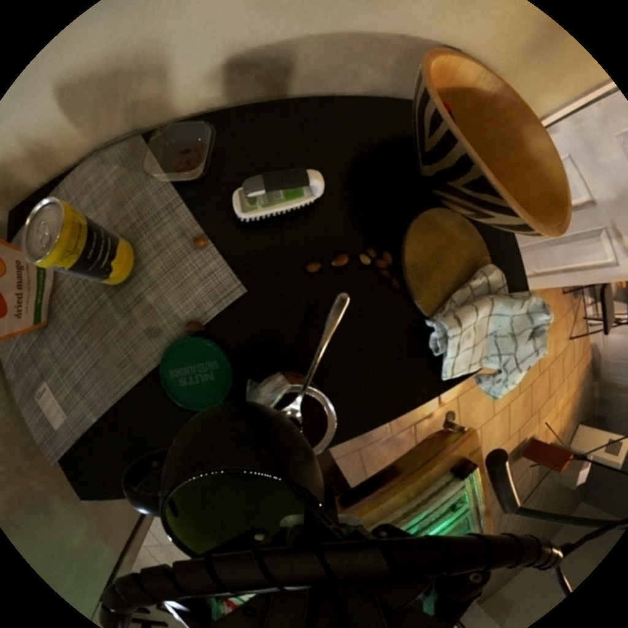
From the end effector fingertips to the green round plastic lid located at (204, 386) it is 0.192 meters.
For alignment with the clear plastic container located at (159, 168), the direction of travel is left.
Seen from the hand camera, aiming at the large wooden bowl located at (462, 162) calls for a shift up.
The gripper's remaining advance to be level with the white checkered cloth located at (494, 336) is 0.202 meters.
Getting the fingertips onto the silver spoon requires moving 0.015 meters to the right, 0.114 meters up and 0.103 meters forward.
